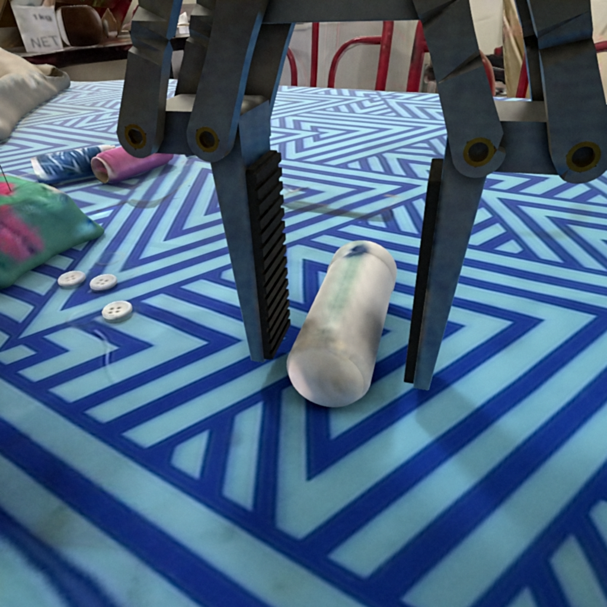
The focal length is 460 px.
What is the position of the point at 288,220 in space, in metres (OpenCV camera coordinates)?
(-0.009, -0.048, 0.269)

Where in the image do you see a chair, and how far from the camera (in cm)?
(384, 42), 103.6 cm

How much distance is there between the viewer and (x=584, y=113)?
8.6 centimetres

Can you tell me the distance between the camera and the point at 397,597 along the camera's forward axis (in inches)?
3.94

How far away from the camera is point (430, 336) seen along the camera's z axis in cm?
12.8

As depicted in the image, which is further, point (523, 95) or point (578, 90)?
point (523, 95)

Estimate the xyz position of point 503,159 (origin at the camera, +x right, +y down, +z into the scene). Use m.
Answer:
(0.041, -0.029, 0.094)

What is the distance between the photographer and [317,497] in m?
0.12

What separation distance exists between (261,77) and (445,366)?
10.9 centimetres

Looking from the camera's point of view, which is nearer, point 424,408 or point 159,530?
point 159,530

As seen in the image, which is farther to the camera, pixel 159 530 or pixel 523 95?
pixel 523 95

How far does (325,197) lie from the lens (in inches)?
11.72

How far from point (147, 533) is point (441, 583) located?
7.0cm

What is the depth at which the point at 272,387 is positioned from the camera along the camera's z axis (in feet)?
0.51

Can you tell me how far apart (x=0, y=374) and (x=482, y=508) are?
16.3 cm

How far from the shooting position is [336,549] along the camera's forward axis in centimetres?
10.9

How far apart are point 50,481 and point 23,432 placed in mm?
24

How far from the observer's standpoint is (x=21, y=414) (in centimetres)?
14.9

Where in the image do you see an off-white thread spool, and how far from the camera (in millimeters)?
(334,374), 135 millimeters
